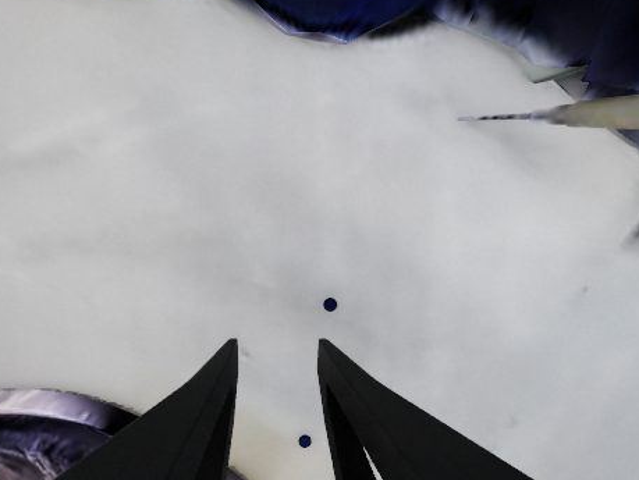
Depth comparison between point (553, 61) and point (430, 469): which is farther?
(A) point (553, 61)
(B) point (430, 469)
(A)
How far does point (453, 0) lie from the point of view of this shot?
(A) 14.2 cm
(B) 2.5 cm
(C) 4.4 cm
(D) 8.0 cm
(A)
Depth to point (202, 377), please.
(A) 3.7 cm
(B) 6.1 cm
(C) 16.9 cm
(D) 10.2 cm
(B)
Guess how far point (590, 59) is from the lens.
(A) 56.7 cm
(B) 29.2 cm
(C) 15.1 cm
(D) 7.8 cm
(C)
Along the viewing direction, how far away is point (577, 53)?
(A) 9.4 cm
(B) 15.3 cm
(B)
